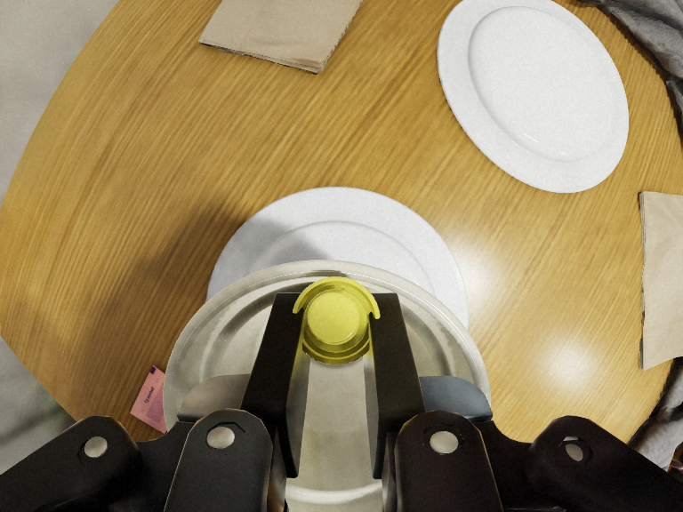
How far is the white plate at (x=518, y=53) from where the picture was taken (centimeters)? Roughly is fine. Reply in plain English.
I'd estimate 22 cm.
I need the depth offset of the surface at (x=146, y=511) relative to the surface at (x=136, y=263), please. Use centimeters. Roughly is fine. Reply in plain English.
Depth difference is -21 cm.
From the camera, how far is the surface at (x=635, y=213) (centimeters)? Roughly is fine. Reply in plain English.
It's 23 cm away.
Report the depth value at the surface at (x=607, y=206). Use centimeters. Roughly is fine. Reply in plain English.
Approximately 23 cm.
